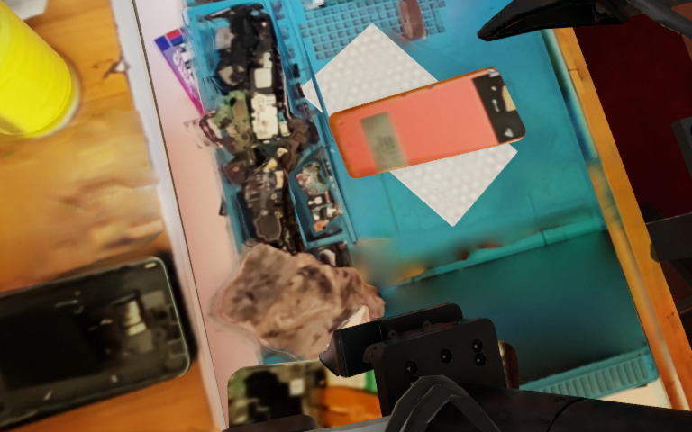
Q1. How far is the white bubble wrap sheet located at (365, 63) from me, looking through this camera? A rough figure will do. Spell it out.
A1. Forty-five centimetres

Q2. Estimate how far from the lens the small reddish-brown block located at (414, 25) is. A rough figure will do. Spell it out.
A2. Forty-six centimetres

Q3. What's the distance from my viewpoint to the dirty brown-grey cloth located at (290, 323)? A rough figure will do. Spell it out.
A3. Forty centimetres

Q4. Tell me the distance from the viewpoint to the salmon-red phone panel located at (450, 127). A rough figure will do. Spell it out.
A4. Forty-three centimetres

